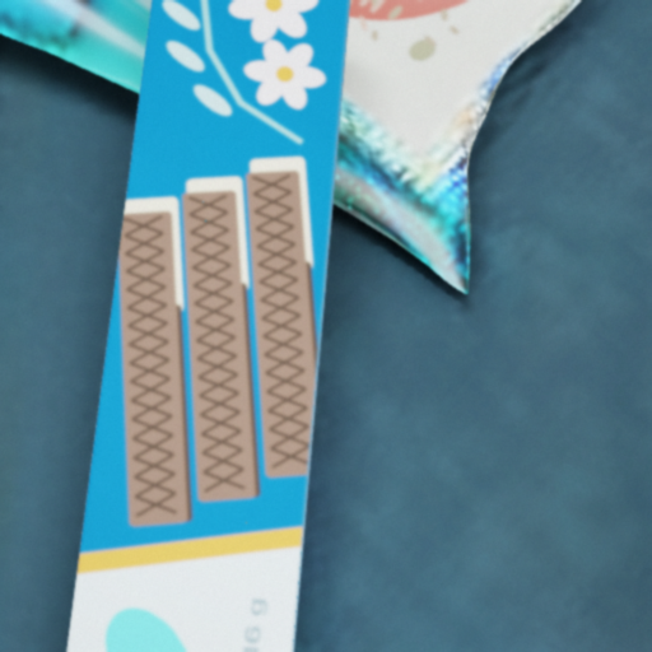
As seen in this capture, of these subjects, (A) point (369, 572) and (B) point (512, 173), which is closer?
(A) point (369, 572)

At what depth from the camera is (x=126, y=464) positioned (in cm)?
35.0

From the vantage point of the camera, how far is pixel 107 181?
0.44 meters

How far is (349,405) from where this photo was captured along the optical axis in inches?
16.48

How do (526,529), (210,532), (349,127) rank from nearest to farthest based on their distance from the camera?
(210,532), (526,529), (349,127)

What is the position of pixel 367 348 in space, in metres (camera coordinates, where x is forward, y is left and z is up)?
(0.426, -0.011, -0.006)

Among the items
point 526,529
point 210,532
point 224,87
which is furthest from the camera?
point 526,529

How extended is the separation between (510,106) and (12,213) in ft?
0.49

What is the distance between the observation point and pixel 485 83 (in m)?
0.45

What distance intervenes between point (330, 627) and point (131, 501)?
2.89 inches

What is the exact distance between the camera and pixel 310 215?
372mm

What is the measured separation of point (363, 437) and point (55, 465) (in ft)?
0.27

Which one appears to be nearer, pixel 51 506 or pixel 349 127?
pixel 51 506

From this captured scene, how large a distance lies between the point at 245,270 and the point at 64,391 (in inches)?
2.95

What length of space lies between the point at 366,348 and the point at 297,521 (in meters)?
0.09

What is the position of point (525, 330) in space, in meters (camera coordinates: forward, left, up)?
(0.433, -0.055, -0.001)

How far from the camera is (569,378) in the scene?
1.404 ft

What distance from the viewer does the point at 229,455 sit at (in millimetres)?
353

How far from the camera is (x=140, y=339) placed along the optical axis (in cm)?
35.9

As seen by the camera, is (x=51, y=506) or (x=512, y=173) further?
(x=512, y=173)

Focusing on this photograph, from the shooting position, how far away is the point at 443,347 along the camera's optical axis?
0.43m

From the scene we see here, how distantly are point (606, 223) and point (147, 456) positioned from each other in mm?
167

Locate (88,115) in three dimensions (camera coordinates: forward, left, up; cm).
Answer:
(44.9, 6.8, 6.1)
